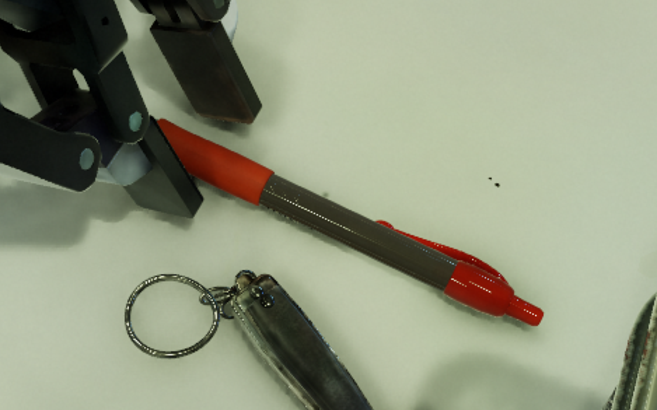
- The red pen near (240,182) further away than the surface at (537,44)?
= No.
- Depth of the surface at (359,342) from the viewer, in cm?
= 29.0
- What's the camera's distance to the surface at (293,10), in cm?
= 34.3
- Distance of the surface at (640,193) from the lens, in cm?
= 32.5
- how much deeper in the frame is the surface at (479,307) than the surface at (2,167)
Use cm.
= 6.5
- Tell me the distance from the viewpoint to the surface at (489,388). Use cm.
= 28.8
